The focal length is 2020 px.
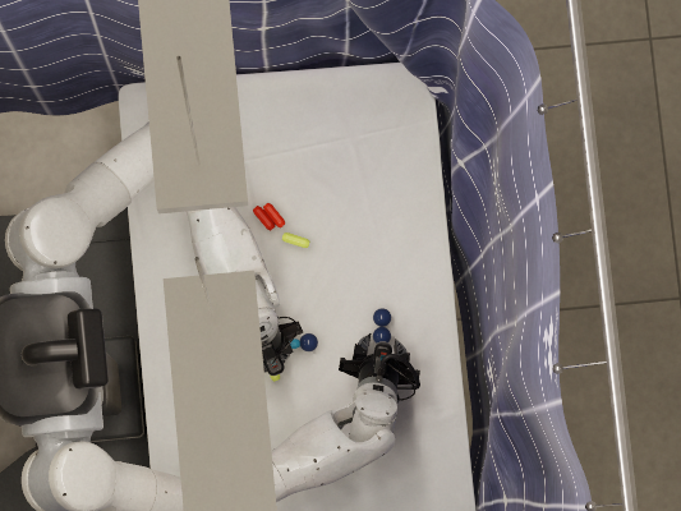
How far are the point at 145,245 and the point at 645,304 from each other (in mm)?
1316

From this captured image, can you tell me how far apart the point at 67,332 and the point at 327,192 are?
2.488ft

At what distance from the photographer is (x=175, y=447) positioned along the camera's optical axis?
3.760 meters

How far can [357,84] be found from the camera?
3.850m

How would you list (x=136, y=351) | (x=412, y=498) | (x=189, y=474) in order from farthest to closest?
1. (x=136, y=351)
2. (x=412, y=498)
3. (x=189, y=474)

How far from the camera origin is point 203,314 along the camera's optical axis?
2333 mm

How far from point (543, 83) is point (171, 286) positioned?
2.417 m

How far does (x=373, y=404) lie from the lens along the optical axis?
3.514 m

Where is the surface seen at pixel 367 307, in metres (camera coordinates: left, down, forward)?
(-0.050, 0.097, 3.803)

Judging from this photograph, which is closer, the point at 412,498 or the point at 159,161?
the point at 159,161

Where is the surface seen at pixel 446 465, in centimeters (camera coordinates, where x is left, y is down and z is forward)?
(-19.8, 39.2, 377.6)

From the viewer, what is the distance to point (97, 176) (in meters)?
3.351

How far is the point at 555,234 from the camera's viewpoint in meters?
2.766

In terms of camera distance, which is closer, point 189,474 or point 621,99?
point 189,474

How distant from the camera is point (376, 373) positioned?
3.606m

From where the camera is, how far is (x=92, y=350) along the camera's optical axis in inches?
124.91

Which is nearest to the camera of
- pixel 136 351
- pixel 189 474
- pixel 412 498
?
pixel 189 474

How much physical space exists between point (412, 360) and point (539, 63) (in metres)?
1.094

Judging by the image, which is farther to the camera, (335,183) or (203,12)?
(335,183)

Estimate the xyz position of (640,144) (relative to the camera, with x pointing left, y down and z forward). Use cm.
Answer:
(-68.4, -25.2, 461.3)

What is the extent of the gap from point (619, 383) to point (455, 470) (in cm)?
113.0

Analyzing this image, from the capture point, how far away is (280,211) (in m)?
3.817

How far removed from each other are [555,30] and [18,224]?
5.708ft
